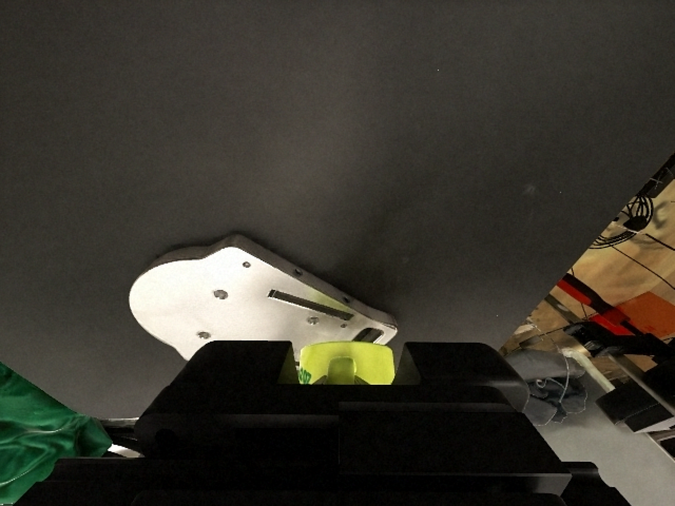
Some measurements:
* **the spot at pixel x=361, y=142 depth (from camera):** 0.165 m.
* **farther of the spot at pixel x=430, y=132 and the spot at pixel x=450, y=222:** The spot at pixel x=450, y=222.
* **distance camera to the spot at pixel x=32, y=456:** 0.331 m.
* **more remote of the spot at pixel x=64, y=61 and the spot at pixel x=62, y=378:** The spot at pixel x=62, y=378.
